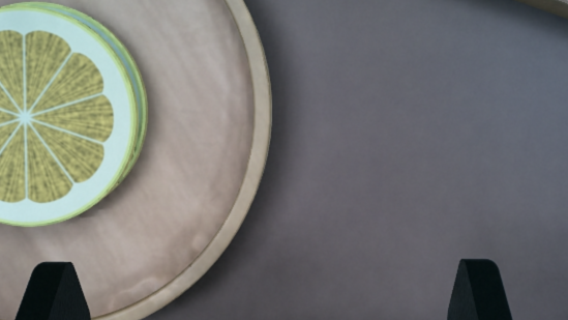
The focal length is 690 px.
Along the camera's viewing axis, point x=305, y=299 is 20.8 cm out.
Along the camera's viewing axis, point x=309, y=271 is 20.7 cm out.
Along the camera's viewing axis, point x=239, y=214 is 18.8 cm out.
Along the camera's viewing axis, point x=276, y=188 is 20.5 cm out.
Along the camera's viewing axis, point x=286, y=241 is 20.6 cm out.
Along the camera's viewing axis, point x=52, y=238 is 19.3 cm out.
